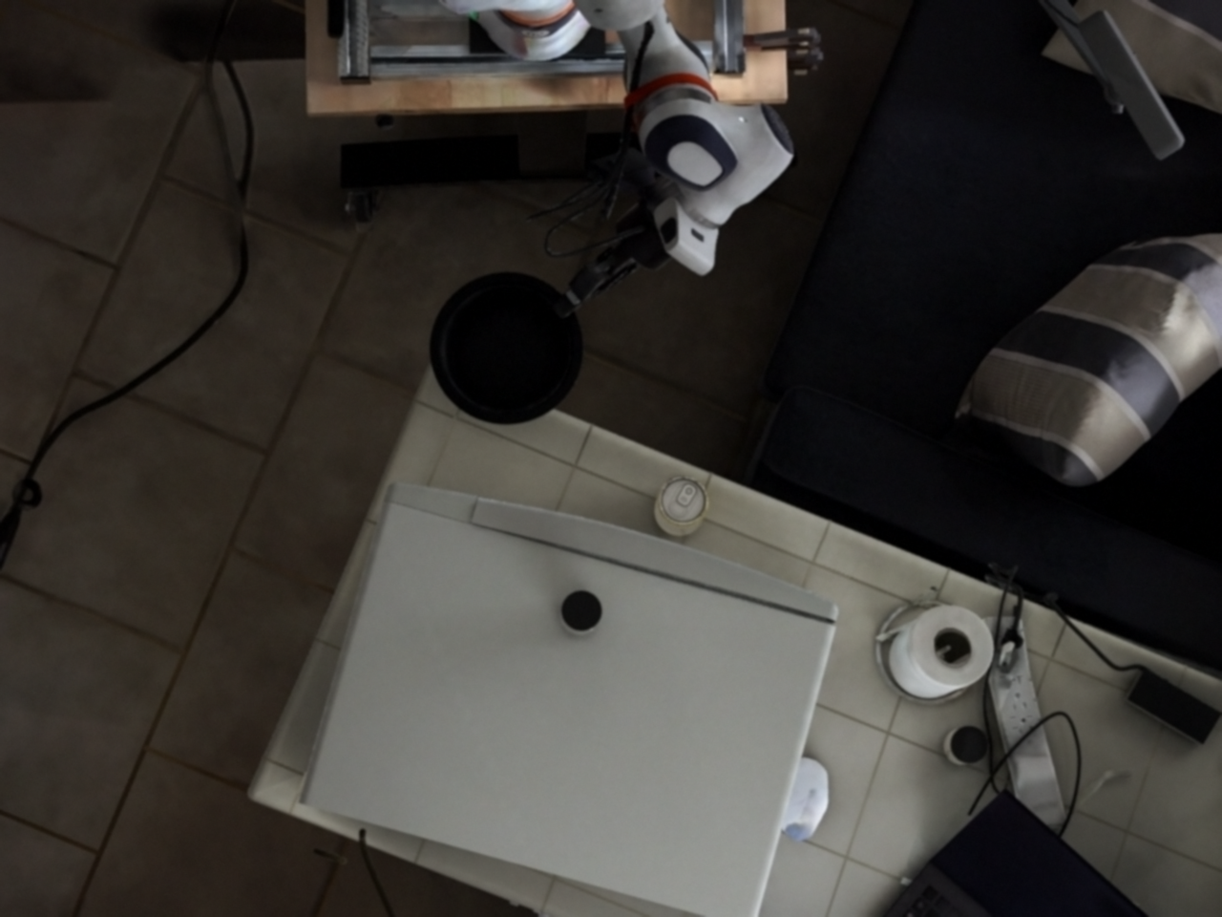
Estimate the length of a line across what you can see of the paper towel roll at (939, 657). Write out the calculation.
Real size: about 12.5 cm
Edges: (897, 609), (966, 688)
Size in the image = sqrt((966 - 897)^2 + (688 - 609)^2) = 105 px
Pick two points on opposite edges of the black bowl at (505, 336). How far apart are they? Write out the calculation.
Real size: about 18.1 cm
Edges: (461, 286), (551, 410)
Size in the image = sqrt((551 - 461)^2 + (410 - 286)^2) = 153 px
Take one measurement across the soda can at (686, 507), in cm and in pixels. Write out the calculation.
Real size: about 6.0 cm
Edges: (656, 497), (705, 513)
Size in the image = sqrt((705 - 656)^2 + (513 - 497)^2) = 52 px
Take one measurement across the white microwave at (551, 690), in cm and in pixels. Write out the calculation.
Real size: about 52.5 cm
Edges: (345, 633), (800, 759)
Size in the image = sqrt((800 - 345)^2 + (759 - 633)^2) = 472 px
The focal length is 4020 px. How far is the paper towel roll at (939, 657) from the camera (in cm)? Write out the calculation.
Distance from the camera = focal length * real size / size in the image = 4020 * 12.5 / 105 = 478.6 cm
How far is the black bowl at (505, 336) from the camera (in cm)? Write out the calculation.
Distance from the camera = focal length * real size / size in the image = 4020 * 18.1 / 153 = 475.6 cm
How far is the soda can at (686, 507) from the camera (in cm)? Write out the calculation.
Distance from the camera = focal length * real size / size in the image = 4020 * 6.0 / 52 = 463.8 cm
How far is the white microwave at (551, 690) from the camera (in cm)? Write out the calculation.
Distance from the camera = focal length * real size / size in the image = 4020 * 52.5 / 472 = 447.1 cm
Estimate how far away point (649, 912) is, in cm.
477.0
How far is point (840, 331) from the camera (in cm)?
533.8
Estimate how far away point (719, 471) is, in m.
5.764
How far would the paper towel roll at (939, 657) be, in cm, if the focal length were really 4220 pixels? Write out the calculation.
Distance from the camera = focal length * real size / size in the image = 4220 * 12.5 / 105 = 502.4 cm
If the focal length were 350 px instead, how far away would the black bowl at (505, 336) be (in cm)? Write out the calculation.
Distance from the camera = focal length * real size / size in the image = 350 * 18.1 / 153 = 41.4 cm
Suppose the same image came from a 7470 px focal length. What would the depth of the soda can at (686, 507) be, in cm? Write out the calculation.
Distance from the camera = focal length * real size / size in the image = 7470 * 6.0 / 52 = 861.9 cm
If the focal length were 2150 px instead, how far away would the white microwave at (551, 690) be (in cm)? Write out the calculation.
Distance from the camera = focal length * real size / size in the image = 2150 * 52.5 / 472 = 239.1 cm
